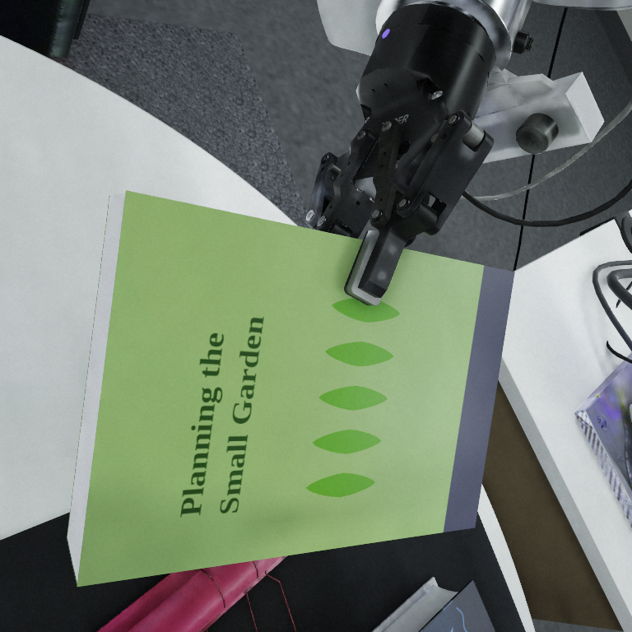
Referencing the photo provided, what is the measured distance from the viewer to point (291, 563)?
0.410m

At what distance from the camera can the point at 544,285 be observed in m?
0.692

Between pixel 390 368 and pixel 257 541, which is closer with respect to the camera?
pixel 257 541

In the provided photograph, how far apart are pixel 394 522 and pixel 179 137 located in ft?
1.190

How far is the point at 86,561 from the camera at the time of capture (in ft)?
0.796

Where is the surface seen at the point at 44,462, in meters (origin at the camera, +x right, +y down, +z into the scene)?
(-0.171, 0.093, 0.343)

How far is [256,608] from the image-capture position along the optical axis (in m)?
0.385

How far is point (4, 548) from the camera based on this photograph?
31.6 centimetres

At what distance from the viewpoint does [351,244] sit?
0.969 ft

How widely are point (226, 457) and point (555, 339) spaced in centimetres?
52.1

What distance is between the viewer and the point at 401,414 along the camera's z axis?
1.072ft

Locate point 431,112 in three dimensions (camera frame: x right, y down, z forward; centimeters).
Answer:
(6.3, -11.1, 29.7)

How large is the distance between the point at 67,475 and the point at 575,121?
1.275 ft

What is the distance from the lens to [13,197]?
1.262 feet

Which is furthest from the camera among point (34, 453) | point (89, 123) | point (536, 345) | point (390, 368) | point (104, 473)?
point (536, 345)

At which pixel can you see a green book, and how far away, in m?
(282, 385), 0.283 m

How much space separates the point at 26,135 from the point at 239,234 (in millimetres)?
247
